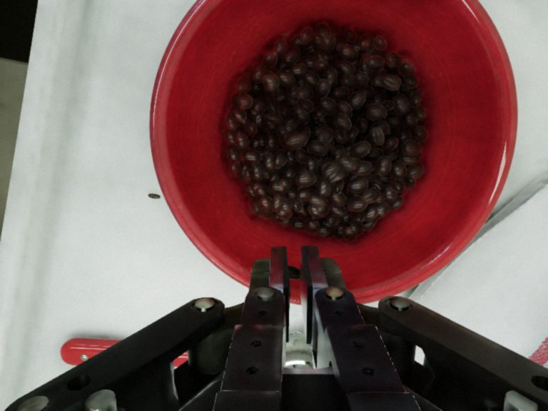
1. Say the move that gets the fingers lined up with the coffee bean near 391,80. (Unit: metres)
Right 0.051 m / up 0.075 m
